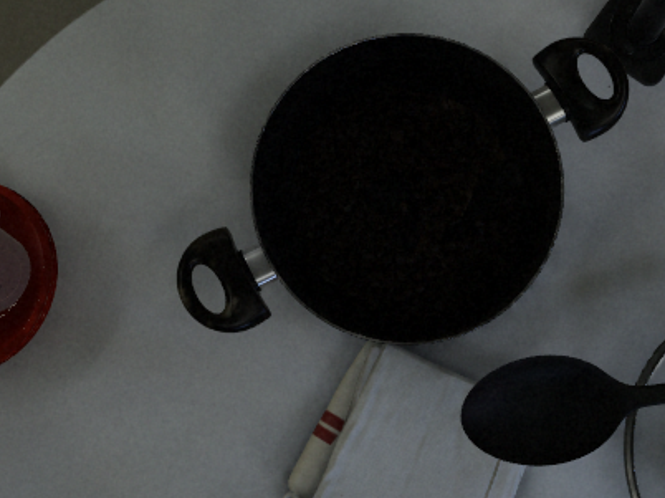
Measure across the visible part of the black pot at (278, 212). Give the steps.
True size ~ 25.8 cm
Opposite edges: (399, 345), (405, 33)
Apparent size = sqrt((405 - 399)**2 + (345 - 33)**2) = 312 px
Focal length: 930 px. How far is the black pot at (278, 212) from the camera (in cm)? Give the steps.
Depth = focal length * true size / apparent size = 930 * 25.8 / 312 = 76.9 cm
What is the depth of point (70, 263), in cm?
83.9
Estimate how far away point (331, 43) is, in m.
0.867
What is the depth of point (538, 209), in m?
0.794
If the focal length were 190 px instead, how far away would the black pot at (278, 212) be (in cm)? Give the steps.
Depth = focal length * true size / apparent size = 190 * 25.8 / 312 = 15.7 cm
